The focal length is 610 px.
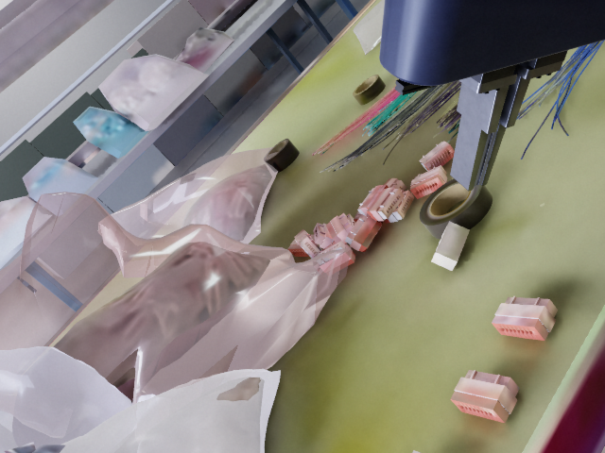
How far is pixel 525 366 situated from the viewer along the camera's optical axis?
0.344 meters

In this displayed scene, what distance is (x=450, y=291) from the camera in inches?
17.29

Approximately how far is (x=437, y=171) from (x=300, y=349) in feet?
0.669

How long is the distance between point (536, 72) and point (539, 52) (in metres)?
0.017

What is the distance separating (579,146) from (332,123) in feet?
1.683

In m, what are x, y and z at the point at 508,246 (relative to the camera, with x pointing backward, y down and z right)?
(-0.433, 0.014, 0.146)

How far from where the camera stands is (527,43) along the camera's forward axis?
1.043 feet

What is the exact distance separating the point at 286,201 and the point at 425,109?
8.64 inches

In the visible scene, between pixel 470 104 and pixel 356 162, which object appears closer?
pixel 470 104

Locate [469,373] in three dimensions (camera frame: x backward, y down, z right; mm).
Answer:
(-352, 85, 96)

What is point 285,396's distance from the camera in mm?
481

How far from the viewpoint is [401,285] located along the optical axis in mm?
487

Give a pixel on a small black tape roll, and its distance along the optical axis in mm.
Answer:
(281, 160), 921 mm

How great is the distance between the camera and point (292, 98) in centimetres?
125.3

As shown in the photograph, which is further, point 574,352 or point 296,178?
point 296,178

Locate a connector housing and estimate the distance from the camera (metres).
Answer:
(482,400), 0.329 metres

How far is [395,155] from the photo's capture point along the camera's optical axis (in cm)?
68.5

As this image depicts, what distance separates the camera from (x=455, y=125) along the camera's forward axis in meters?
0.634
